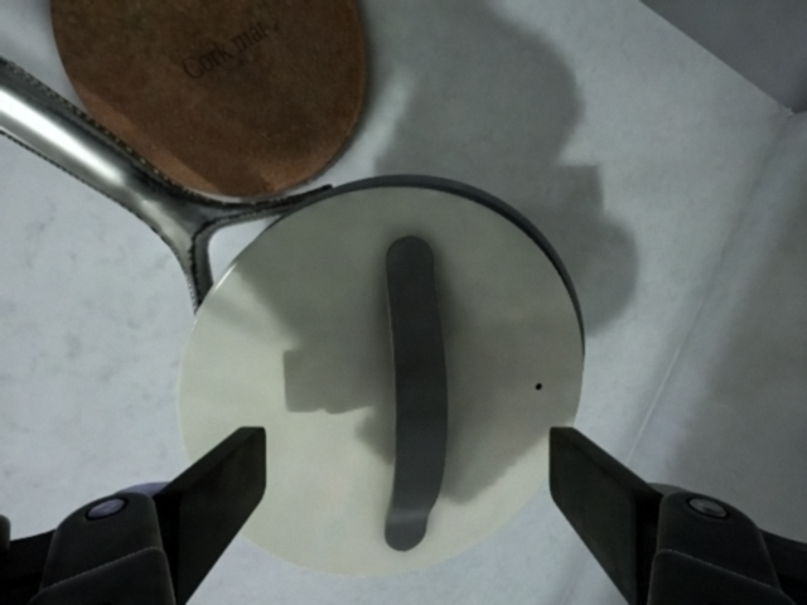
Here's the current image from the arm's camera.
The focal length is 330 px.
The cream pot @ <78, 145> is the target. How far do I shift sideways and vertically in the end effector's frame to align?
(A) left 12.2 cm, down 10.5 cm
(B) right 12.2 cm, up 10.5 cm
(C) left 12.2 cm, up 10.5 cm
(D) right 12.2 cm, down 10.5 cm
C
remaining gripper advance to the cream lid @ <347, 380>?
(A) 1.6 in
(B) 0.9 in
A
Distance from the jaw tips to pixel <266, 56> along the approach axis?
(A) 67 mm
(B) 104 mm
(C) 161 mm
B
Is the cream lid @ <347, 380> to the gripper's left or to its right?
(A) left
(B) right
A
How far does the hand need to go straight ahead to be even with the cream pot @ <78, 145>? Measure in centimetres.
1.1 cm.
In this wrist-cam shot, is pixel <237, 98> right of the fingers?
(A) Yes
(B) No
B
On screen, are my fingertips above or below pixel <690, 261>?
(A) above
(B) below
B
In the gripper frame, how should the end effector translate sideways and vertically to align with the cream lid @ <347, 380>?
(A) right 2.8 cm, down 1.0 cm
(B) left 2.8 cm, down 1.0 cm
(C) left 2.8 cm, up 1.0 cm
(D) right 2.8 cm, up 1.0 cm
C
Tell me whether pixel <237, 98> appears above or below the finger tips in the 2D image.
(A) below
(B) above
B
